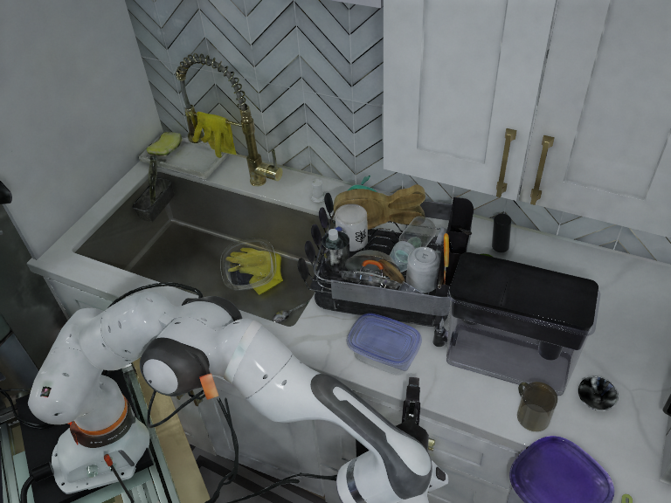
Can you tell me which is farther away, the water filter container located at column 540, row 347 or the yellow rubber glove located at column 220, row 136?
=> The yellow rubber glove is more distant.
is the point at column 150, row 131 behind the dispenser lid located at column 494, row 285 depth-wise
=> Yes.
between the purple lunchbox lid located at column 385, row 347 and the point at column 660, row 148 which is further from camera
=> The purple lunchbox lid located at column 385, row 347 is the farther one.
